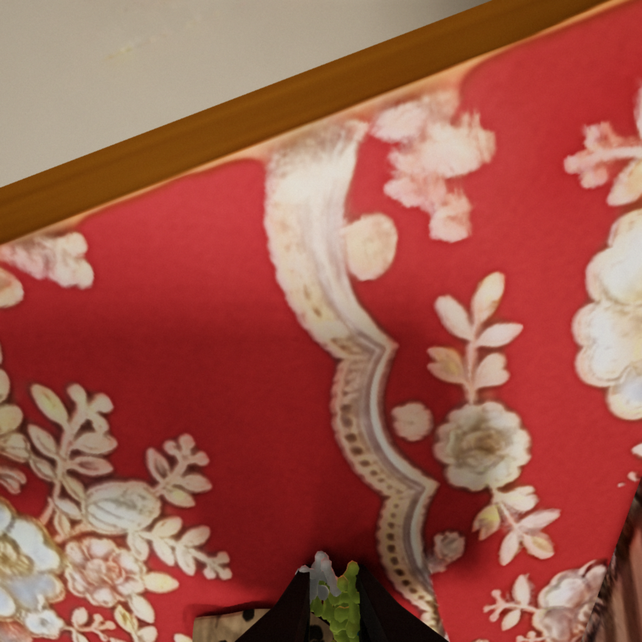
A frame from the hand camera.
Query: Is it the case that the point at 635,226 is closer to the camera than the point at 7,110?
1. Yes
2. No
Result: 1
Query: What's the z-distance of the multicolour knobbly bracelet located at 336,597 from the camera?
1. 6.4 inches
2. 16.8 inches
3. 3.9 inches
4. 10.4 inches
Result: 3
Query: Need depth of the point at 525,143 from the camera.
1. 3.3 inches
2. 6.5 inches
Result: 1
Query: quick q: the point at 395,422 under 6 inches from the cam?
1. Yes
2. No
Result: 1
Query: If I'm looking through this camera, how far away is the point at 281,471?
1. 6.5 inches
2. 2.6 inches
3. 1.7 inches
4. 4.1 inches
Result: 4
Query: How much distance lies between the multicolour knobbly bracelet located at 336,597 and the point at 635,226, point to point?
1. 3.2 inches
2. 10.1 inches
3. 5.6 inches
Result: 3
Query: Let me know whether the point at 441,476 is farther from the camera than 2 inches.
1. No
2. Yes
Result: 2
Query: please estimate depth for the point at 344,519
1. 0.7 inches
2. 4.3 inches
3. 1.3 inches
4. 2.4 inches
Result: 2
